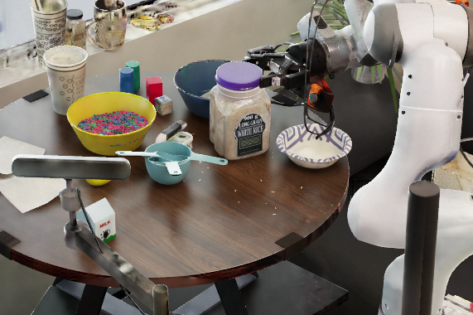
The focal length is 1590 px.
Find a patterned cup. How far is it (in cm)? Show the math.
Location: (73, 72)
Edges: (48, 83), (85, 76)
Size in pixels = sqrt((85 - 48)^2 + (83 - 76)^2) = 38 px
Actual size ≈ 7.6 cm
Depth = focal length * actual size / size in pixels = 1590 * 7.6 / 38 = 318.0 cm
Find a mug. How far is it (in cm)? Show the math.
Location: (113, 13)
Edges: (87, 24), (126, 24)
Size in pixels = 126 - 87 = 39 px
Actual size ≈ 9.9 cm
Depth = focal length * actual size / size in pixels = 1590 * 9.9 / 39 = 403.6 cm
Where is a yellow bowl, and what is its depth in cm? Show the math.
Location: (91, 106)
Edges: (70, 123), (151, 123)
Size in pixels = 151 - 70 = 81 px
Actual size ≈ 16.8 cm
Depth = focal length * actual size / size in pixels = 1590 * 16.8 / 81 = 329.8 cm
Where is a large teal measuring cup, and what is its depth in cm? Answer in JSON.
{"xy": [163, 175], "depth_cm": 303.0}
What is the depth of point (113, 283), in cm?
281.5
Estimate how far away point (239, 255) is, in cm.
287.6
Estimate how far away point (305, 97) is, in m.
3.105
